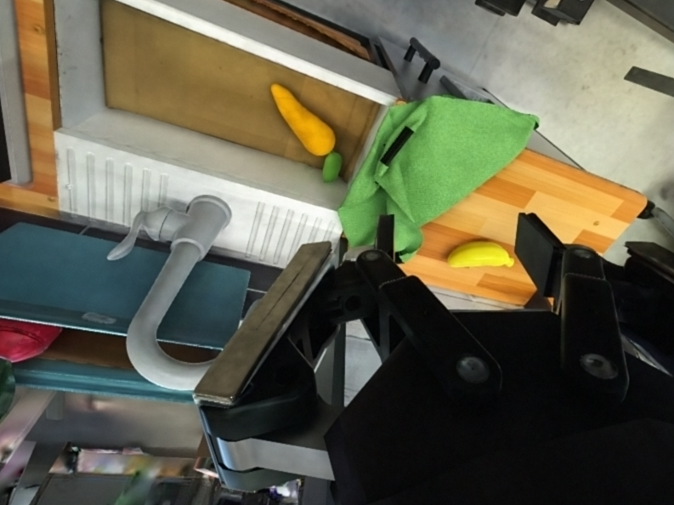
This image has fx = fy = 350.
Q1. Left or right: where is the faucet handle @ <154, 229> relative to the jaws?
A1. Left.

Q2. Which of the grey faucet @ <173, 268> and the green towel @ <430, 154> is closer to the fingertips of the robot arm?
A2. The green towel.

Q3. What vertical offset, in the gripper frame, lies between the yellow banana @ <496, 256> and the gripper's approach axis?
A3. Down: 17.1 cm.

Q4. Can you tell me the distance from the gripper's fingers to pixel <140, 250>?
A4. 38.2 cm.

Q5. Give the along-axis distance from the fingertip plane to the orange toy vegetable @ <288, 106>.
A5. 29.9 cm.

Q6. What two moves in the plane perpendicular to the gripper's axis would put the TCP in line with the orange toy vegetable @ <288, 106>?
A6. Left: 15.9 cm and up: 2.3 cm.

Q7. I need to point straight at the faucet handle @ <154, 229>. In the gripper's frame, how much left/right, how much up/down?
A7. Left: 28.1 cm and down: 8.9 cm.

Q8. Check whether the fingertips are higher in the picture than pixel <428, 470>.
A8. Yes.

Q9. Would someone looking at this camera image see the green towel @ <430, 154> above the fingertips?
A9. Yes.

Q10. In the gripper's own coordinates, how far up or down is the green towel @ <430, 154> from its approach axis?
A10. Down: 2.5 cm.

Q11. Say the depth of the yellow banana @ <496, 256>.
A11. 48.4 cm.

